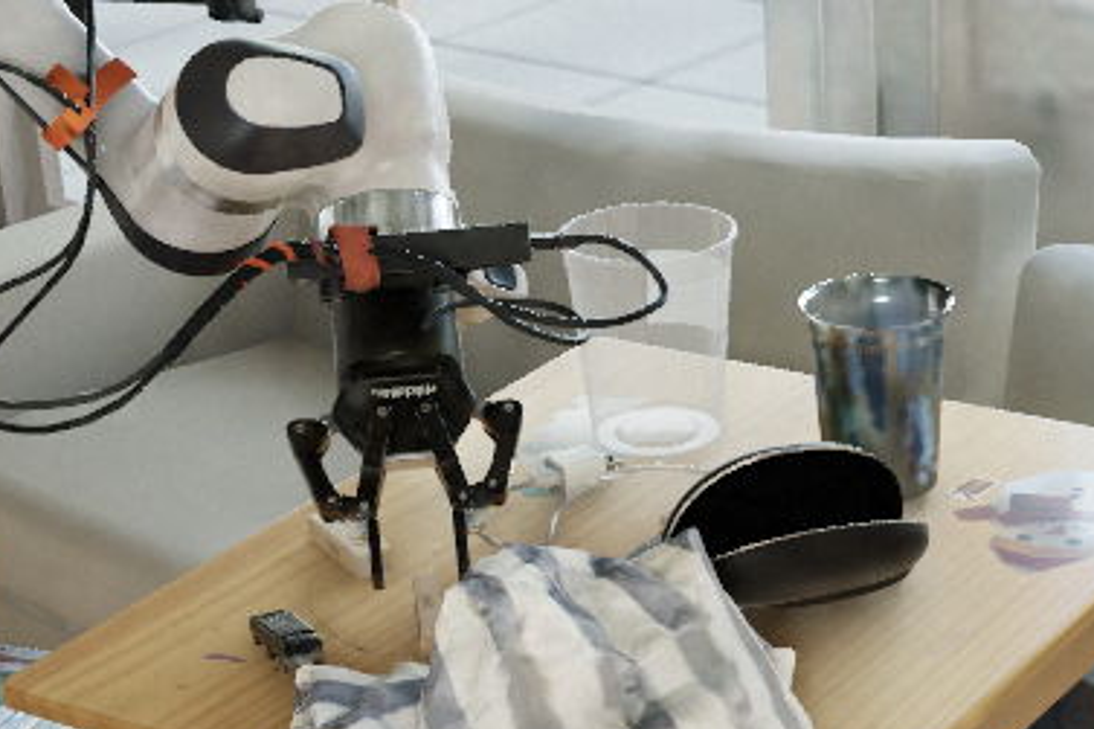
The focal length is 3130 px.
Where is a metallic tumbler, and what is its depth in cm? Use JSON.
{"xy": [883, 413], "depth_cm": 188.7}
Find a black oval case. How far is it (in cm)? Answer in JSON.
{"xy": [773, 506], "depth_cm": 181.2}
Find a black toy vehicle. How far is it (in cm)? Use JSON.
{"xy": [265, 631], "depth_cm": 177.1}
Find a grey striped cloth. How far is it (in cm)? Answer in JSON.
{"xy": [549, 640], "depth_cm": 163.0}
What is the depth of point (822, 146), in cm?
333.3
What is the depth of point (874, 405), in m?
1.89
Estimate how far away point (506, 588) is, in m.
1.65
